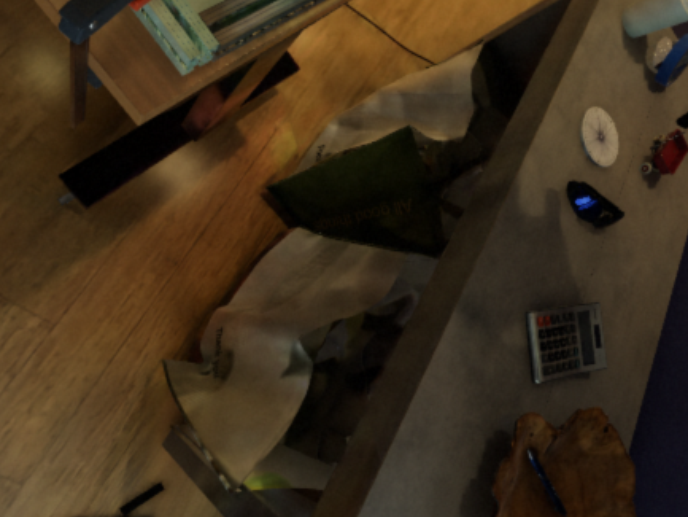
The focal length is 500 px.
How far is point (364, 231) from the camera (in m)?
1.248
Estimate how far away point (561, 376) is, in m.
0.735
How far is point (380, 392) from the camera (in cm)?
66.2
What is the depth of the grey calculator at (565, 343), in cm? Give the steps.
Actual size ≈ 10.0 cm
Opposite edges: (561, 307), (569, 375)
Size in pixels = sqrt((569 - 561)^2 + (375 - 307)^2) = 68 px
Depth = focal length * actual size / size in pixels = 500 * 10.0 / 68 = 73.5 cm
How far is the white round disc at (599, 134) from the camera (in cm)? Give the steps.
Actual size ≈ 10.4 cm
Opposite edges: (599, 108), (599, 166)
Size in pixels = 166 - 108 = 58 px
Depth = focal length * actual size / size in pixels = 500 * 10.4 / 58 = 89.7 cm
